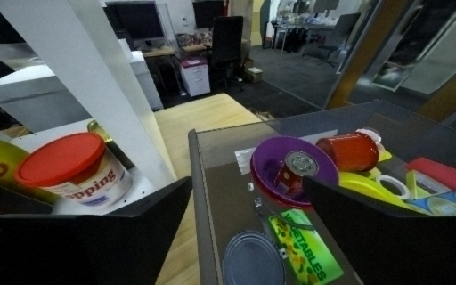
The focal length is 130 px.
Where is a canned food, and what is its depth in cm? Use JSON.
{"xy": [290, 174], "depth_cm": 23.4}
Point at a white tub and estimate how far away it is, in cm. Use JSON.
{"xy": [103, 184], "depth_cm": 21.5}
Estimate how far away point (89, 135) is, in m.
0.22
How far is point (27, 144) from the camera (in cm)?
37.1
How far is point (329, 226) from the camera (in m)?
0.08
